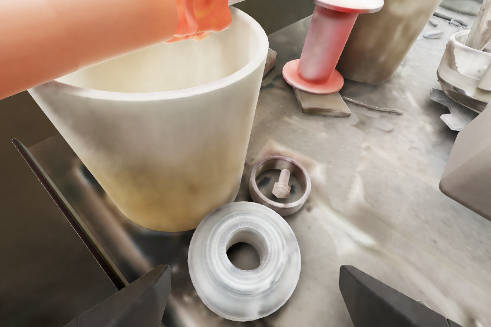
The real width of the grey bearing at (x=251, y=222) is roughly 49 mm.
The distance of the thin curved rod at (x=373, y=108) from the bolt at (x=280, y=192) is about 126 mm.
